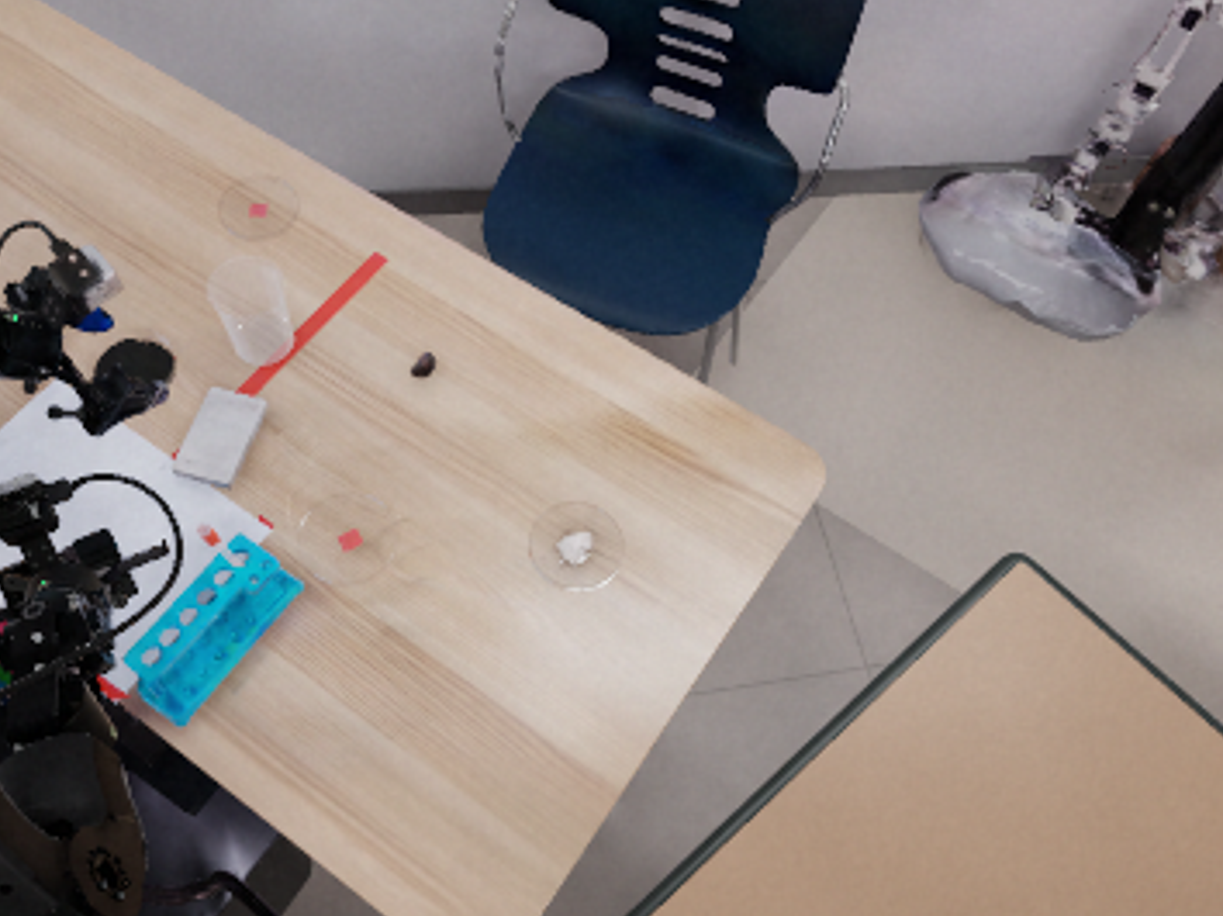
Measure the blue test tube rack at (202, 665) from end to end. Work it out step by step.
Real size ≈ 17.0 cm
Edges: (145, 701), (270, 557)
Size in the image = √((270 − 145)² + (701 − 557)²) = 191 px
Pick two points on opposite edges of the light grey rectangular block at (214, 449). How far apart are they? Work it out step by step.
Real size ≈ 10.2 cm
Edges: (199, 480), (242, 394)
Size in the image = √((242 − 199)² + (480 − 394)²) = 96 px
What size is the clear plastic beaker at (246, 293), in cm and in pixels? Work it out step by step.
Real size ≈ 11.2 cm
Edges: (240, 255), (259, 365)
Size in the image = √((259 − 240)² + (365 − 255)²) = 112 px
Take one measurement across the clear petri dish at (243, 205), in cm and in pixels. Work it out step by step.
Real size ≈ 9.4 cm
Edges: (218, 207), (300, 207)
Size in the image = 300 − 218 = 82 px
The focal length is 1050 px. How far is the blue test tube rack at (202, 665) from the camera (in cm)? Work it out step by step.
Distance from the camera = focal length × real size / size in the image = 1050 × 17.0 / 191 = 93.5 cm
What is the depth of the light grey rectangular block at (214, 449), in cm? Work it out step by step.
Distance from the camera = focal length × real size / size in the image = 1050 × 10.2 / 96 = 111.6 cm
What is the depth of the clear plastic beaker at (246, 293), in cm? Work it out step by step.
Distance from the camera = focal length × real size / size in the image = 1050 × 11.2 / 112 = 105.0 cm
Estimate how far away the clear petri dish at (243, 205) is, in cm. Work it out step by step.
Distance from the camera = focal length × real size / size in the image = 1050 × 9.4 / 82 = 120.4 cm
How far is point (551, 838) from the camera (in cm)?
89.6
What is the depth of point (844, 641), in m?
1.766
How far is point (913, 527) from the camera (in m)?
1.860
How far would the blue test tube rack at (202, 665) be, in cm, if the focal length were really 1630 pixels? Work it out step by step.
Distance from the camera = focal length × real size / size in the image = 1630 × 17.0 / 191 = 145.1 cm
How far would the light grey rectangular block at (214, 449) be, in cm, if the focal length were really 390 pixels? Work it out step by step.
Distance from the camera = focal length × real size / size in the image = 390 × 10.2 / 96 = 41.4 cm
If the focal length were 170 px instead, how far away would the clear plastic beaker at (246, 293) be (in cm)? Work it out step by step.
Distance from the camera = focal length × real size / size in the image = 170 × 11.2 / 112 = 17.0 cm
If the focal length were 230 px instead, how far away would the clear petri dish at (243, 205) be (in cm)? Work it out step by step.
Distance from the camera = focal length × real size / size in the image = 230 × 9.4 / 82 = 26.4 cm
